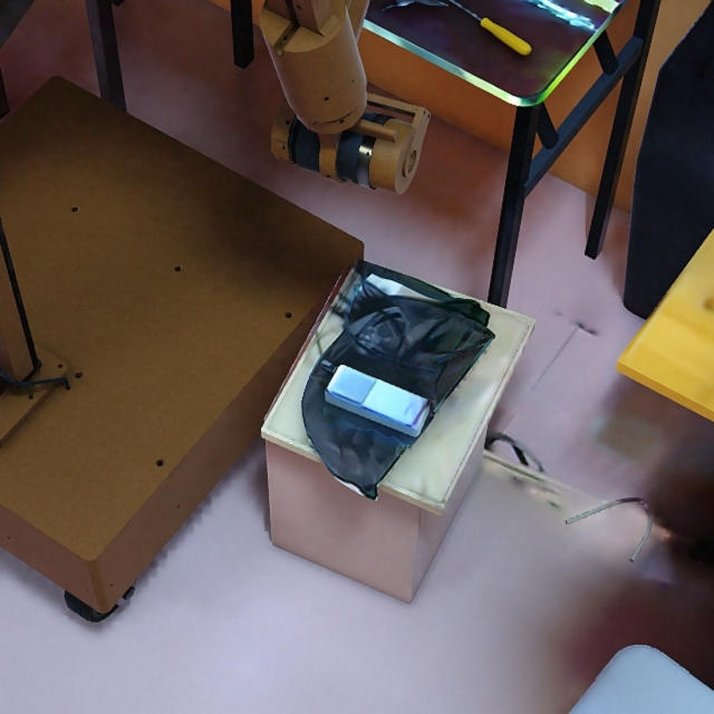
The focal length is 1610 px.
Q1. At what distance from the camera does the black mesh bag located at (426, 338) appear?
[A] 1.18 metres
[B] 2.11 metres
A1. [B]

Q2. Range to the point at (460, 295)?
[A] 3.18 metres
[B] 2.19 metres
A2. [B]

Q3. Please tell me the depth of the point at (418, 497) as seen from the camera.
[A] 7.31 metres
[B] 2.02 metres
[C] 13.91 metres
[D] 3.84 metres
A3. [B]

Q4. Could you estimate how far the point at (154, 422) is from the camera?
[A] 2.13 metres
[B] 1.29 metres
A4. [A]

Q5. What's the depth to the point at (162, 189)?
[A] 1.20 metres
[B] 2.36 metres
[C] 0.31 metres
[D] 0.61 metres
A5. [B]

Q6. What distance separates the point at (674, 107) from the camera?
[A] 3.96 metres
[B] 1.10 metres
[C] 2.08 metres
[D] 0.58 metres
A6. [C]

